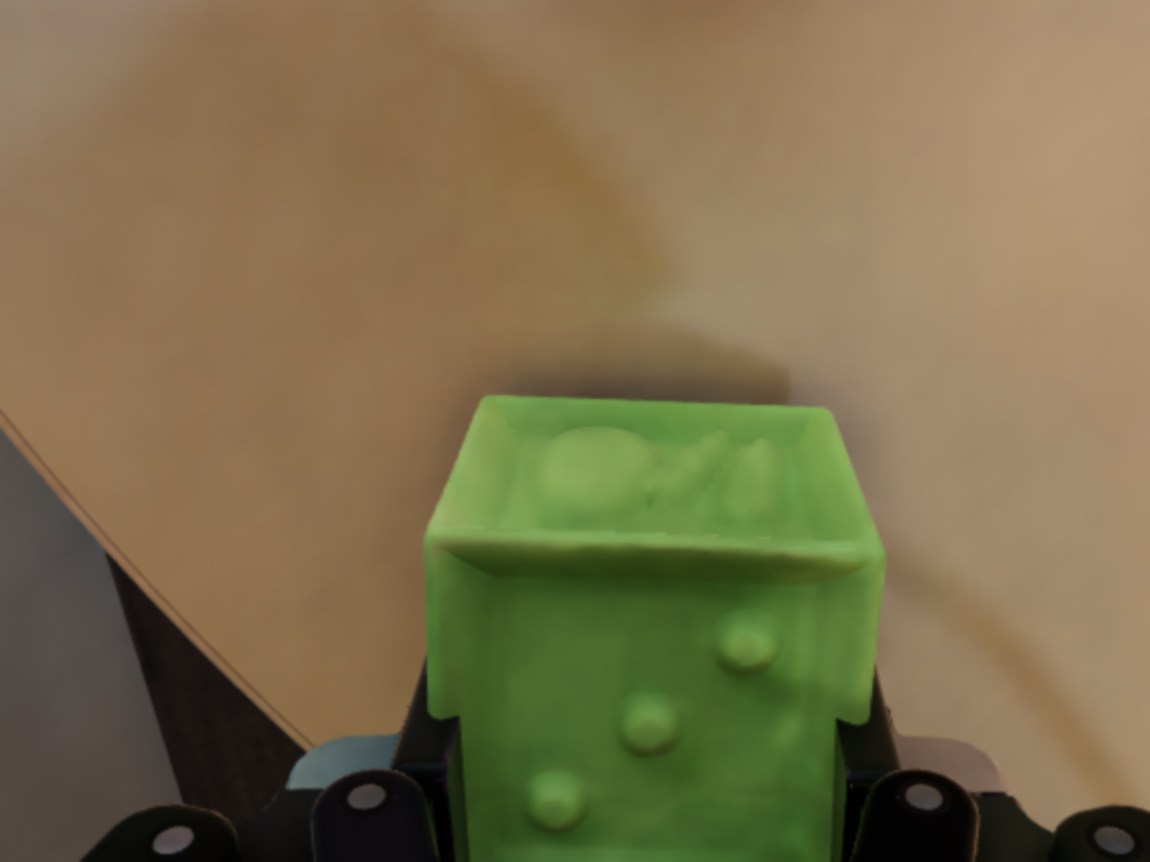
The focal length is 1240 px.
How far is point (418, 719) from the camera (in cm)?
14.8
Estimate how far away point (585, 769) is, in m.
0.155
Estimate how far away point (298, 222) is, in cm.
19.9
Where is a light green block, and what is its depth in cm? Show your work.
Location: (635, 675)
Opposite edges: (425, 628), (878, 628)
Size in pixels = 878 - 425 = 453 px
Actual size: about 5.3 cm
Depth = focal length * actual size / size in pixels = 1240 * 5.3 / 453 = 14.5 cm
